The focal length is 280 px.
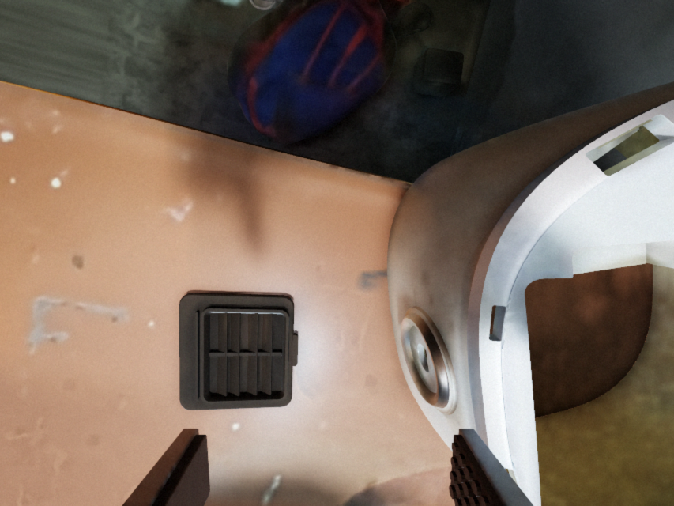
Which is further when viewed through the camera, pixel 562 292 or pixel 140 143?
pixel 562 292

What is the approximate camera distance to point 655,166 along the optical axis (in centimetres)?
7.6

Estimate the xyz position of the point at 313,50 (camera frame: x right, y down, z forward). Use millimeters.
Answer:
(-57, -468, 651)

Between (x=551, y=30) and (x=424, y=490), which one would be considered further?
(x=551, y=30)

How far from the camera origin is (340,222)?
18.5cm

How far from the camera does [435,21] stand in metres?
0.836

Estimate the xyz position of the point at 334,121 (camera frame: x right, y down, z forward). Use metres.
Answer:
(-0.008, -0.344, 0.737)

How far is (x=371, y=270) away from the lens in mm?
192

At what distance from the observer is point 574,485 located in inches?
6.78

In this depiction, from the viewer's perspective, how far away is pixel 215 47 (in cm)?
76.2

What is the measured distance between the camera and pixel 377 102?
840 mm

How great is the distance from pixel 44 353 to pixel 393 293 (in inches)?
8.65

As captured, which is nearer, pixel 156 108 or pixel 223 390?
pixel 223 390

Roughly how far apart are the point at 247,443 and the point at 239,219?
155 mm

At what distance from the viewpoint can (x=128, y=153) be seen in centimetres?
16.3

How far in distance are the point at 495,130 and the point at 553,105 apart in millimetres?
160

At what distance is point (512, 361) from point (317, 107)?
70.9cm

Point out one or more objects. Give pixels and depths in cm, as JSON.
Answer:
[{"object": "dark vent grille", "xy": [248, 339], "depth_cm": 18.4}]
